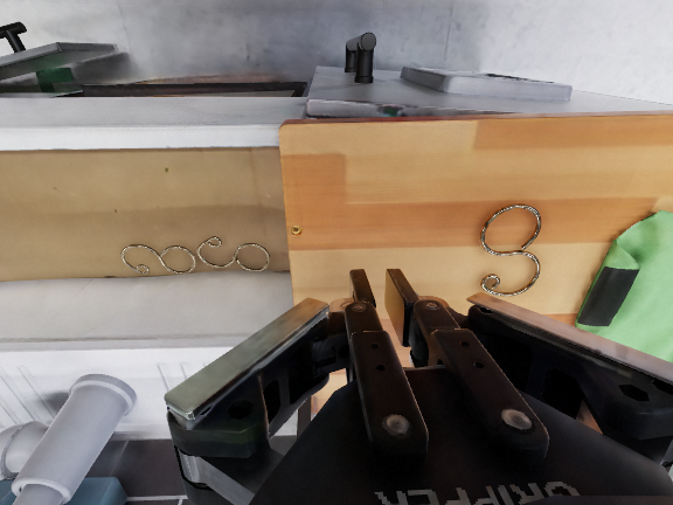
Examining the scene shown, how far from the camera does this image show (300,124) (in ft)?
0.57

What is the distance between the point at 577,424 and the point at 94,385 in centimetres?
31.4

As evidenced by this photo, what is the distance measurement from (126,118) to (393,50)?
0.59m

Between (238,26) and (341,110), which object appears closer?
(341,110)

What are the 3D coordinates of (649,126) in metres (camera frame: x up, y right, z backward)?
(0.067, 0.166, -0.182)

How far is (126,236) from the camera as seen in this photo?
0.31 metres

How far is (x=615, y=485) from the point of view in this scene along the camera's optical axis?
6.4 centimetres

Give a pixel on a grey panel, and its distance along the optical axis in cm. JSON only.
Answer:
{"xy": [477, 88], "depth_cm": 27.0}

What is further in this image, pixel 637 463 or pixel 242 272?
pixel 242 272

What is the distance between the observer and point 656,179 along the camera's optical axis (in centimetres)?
19.8

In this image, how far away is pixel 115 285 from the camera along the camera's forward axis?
32.7cm

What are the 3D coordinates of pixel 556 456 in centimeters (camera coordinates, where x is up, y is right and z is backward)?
(-4.1, 4.5, -6.9)

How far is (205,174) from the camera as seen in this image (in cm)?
27.5

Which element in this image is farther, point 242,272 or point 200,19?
point 200,19

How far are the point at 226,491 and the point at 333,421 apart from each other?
0.03 metres

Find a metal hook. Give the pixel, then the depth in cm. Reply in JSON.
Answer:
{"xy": [486, 247], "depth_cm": 21.2}

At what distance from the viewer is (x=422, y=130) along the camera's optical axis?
0.18 metres

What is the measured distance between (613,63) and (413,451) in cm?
92.2

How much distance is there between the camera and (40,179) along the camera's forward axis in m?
0.27
